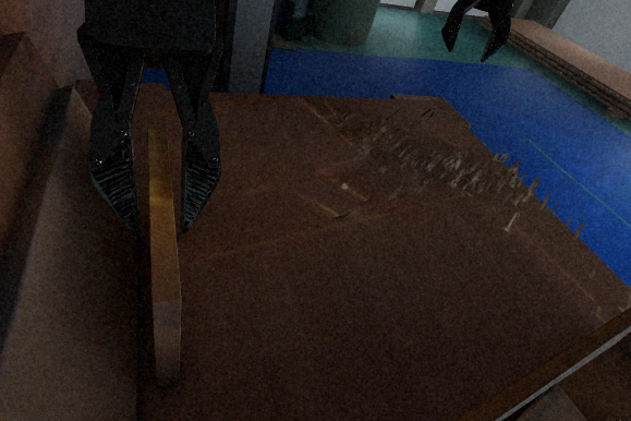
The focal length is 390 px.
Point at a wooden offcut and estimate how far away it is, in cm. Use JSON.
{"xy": [165, 224], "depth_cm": 25.5}
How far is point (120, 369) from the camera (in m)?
0.26
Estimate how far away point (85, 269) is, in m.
0.26
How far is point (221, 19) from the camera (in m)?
0.91
